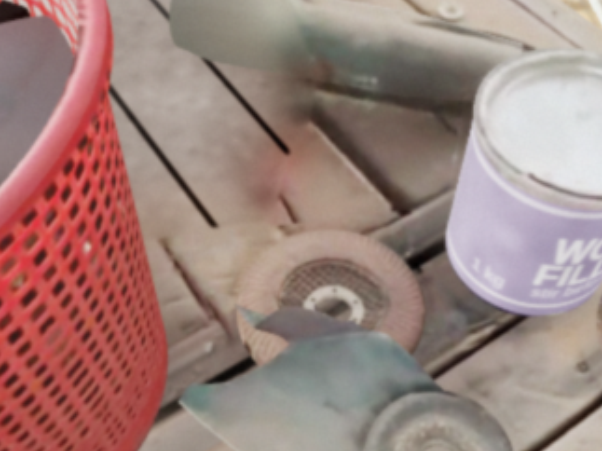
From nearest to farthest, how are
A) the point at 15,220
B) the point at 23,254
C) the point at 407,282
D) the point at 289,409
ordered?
1. the point at 15,220
2. the point at 23,254
3. the point at 289,409
4. the point at 407,282

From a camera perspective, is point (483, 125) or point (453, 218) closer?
point (483, 125)

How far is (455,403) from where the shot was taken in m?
0.379

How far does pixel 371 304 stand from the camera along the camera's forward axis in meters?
0.422

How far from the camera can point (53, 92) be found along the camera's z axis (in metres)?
0.257

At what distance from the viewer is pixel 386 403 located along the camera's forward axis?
386 millimetres

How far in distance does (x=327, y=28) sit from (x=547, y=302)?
0.826ft

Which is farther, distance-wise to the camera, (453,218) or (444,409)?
(453,218)

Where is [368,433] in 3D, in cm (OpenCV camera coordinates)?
(3.9, 11.9, 37.8)

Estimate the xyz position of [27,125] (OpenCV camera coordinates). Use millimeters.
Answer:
(-93, -33, 247)

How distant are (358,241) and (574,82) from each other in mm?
161

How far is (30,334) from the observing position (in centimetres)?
23.1

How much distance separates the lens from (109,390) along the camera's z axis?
1.011ft

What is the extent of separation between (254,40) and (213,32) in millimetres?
32

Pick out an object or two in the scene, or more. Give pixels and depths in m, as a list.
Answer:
- grey-green sandpaper scrap [323, 442]: 0.372 m
- purple wood filler tub [520, 254]: 0.376 m

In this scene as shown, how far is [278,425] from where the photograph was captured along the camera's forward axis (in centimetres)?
37.8

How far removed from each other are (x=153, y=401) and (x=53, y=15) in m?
0.201

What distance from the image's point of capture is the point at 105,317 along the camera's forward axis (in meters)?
0.278
